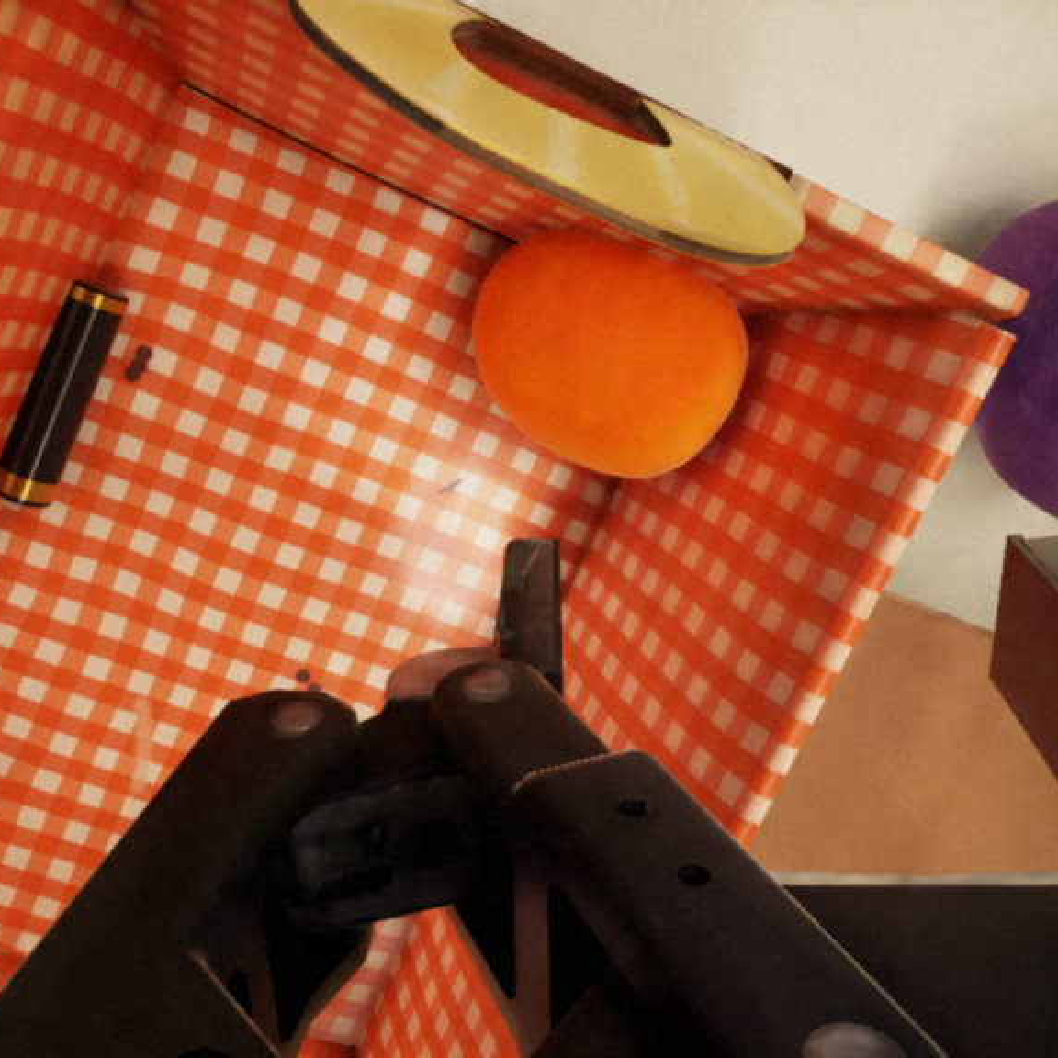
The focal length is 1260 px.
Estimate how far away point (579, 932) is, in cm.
10.2
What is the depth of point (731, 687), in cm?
23.9
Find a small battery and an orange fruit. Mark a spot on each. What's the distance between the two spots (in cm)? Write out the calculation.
Small battery: at (81, 329), depth ≈ 26.0 cm
Orange fruit: at (656, 346), depth ≈ 24.0 cm
Gap across the image ≈ 11.6 cm
Depth gap = 26.0 - 24.0 = 2.0 cm
Distance = √(gap across the image² + depth gap²) = √(11.6² + 2.0²) = 11.8 cm
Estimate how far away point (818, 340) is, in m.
0.245
